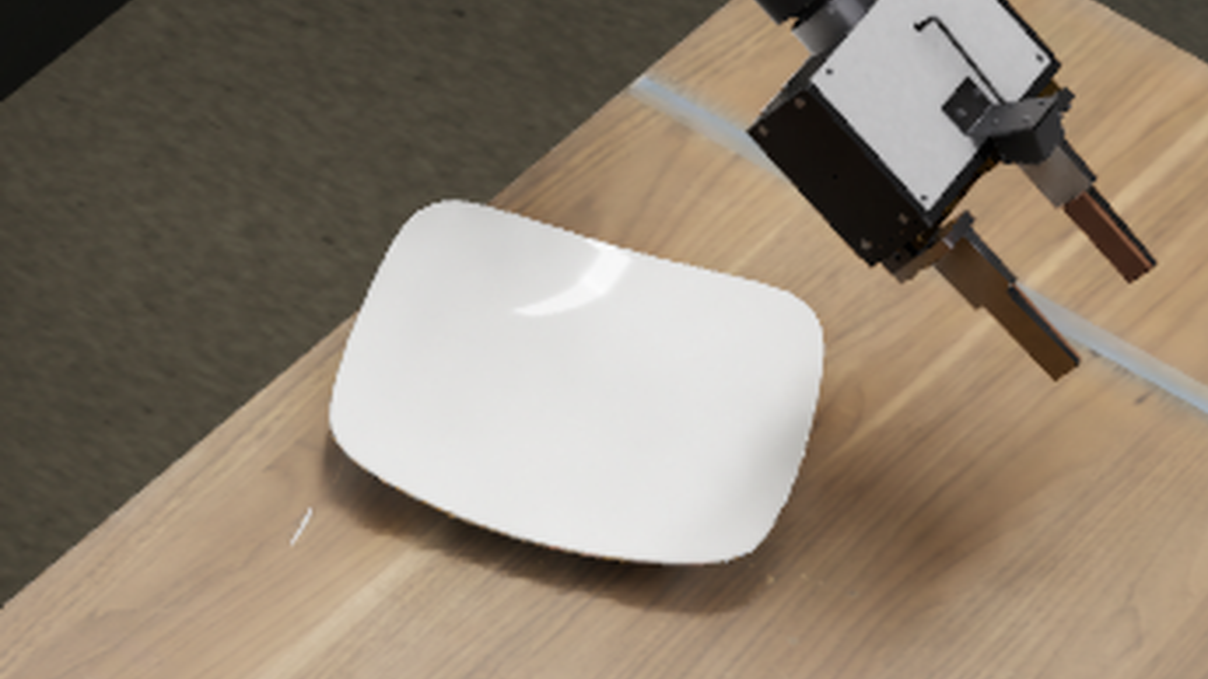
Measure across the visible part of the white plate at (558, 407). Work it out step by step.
True span ≈ 21.1 cm
Edges: (354, 331), (801, 456)
Span in the image = √((801 − 354)² + (456 − 331)²) = 464 px
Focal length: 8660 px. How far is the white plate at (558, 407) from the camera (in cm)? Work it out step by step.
Distance from the camera = focal length × true span / span in the image = 8660 × 21.1 / 464 = 393.8 cm
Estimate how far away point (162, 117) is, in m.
5.396
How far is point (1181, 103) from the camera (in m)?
4.205
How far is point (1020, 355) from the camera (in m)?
4.043
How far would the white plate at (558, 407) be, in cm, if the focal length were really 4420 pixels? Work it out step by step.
Distance from the camera = focal length × true span / span in the image = 4420 × 21.1 / 464 = 201.0 cm
